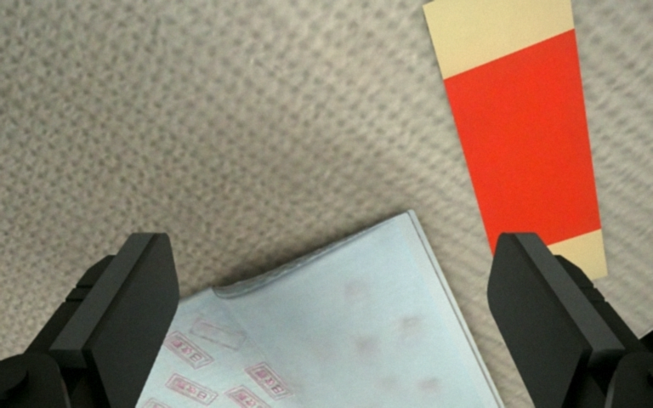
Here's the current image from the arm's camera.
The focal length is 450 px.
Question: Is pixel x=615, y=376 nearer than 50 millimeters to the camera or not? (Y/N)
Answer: N

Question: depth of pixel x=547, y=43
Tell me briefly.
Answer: Depth: 231 millimeters.

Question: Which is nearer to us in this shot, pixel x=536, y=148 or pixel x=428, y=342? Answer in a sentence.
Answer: Pixel x=536, y=148 is closest.

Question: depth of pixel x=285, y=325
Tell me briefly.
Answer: Roughly 298 millimeters from the viewpoint.

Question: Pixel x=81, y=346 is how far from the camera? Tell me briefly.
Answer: Approximately 71 millimeters.

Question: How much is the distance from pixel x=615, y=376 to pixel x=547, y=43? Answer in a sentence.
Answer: They're about 209 millimeters apart.

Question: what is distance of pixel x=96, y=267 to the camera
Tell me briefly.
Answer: 95 millimeters, roughly.

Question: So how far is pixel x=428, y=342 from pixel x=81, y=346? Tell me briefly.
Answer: Estimated: 283 millimeters.

